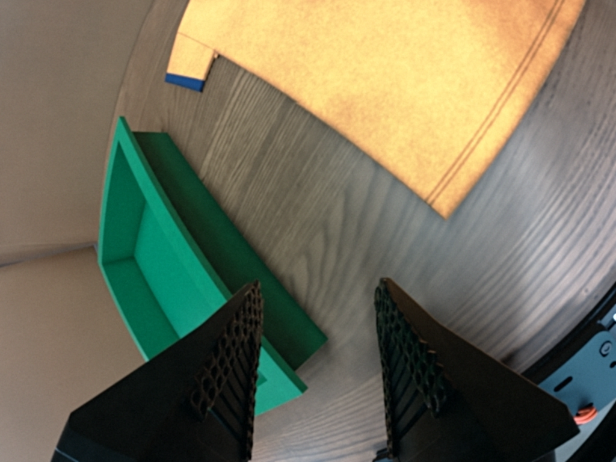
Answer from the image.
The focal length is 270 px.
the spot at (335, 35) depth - 17.5 cm
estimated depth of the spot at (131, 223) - 38.4 cm
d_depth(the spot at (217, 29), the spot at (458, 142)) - 9.3 cm
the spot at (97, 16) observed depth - 27.1 cm
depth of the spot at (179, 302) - 36.7 cm
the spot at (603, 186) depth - 9.8 cm
